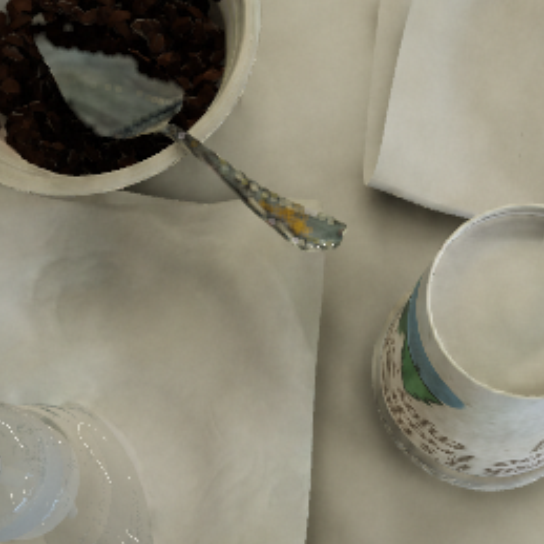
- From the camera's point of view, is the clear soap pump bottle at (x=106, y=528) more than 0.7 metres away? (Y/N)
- N
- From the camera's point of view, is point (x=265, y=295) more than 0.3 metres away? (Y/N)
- Y
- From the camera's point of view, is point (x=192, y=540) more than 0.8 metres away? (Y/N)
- N
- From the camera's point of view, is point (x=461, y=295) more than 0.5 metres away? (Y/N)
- N
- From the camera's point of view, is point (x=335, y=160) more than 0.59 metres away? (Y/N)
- N
